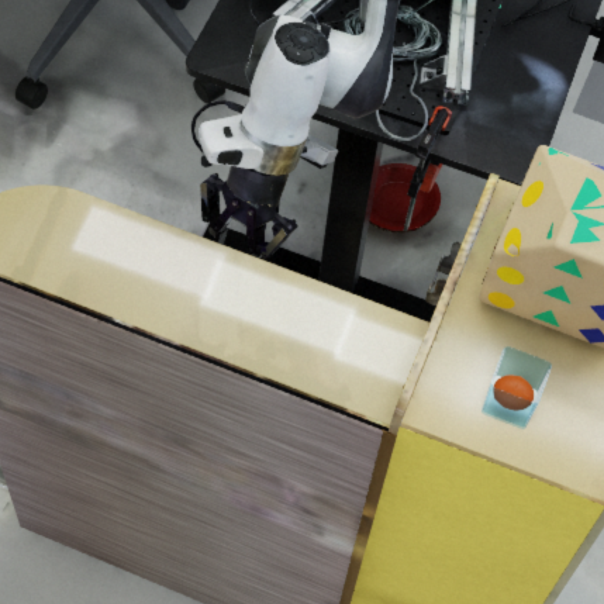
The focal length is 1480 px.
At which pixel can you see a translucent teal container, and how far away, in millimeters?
[511, 359], 1773 millimeters

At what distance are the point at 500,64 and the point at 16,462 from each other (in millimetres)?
1034

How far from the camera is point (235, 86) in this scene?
2.39 m

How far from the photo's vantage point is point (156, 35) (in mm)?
3316

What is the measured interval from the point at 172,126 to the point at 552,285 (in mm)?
1586

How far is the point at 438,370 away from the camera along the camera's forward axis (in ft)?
5.96

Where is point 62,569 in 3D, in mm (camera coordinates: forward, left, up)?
(2709, 438, -489)

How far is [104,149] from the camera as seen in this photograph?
315.9cm

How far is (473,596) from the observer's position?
2161mm

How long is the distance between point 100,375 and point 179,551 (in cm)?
59.7

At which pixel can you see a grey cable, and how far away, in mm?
(420, 54), 2397 mm

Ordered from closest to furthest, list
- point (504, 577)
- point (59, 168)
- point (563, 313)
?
point (563, 313) → point (504, 577) → point (59, 168)

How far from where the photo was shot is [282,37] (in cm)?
176.4

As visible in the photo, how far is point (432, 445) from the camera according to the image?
1.80 m

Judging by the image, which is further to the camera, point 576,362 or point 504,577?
point 504,577

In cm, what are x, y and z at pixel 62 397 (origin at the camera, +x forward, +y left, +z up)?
(211.9, 34.3, -13.7)

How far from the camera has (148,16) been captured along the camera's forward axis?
3.34 m

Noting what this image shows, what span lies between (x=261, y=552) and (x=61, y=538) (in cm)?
52.3

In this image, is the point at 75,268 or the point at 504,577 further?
the point at 504,577
